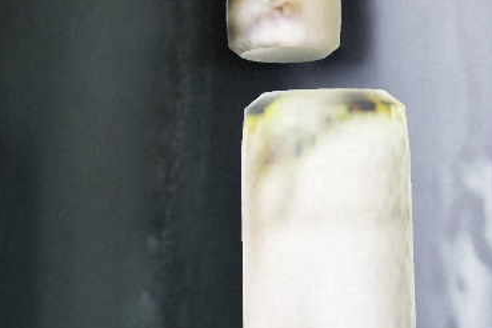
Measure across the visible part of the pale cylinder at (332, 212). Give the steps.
Actual span ≈ 2.1 cm
Edge pixels: (242, 214), (411, 212)
Span in pixels = sqrt((411 - 242)^2 + (214 - 212)^2) = 169 px
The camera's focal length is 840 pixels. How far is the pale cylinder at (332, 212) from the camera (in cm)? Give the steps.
Depth = focal length * actual span / span in pixels = 840 * 2.1 / 169 = 10.4 cm
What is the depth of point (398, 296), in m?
0.10
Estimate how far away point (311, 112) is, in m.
0.10
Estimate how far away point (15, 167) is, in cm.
18.1
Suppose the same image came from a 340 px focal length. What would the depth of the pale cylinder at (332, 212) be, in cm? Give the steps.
Depth = focal length * actual span / span in pixels = 340 * 2.1 / 169 = 4.2 cm
